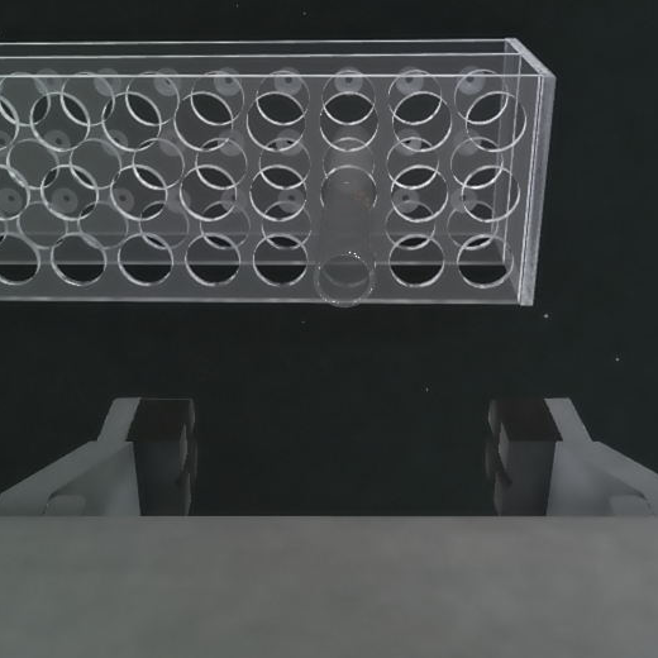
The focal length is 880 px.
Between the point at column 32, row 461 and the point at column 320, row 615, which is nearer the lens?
point at column 320, row 615
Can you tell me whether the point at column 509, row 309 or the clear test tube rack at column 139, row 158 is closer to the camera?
clear test tube rack at column 139, row 158
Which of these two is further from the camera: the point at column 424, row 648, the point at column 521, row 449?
point at column 521, row 449
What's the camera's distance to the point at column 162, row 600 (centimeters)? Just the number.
10.7
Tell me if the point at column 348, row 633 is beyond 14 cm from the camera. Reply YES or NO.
NO.
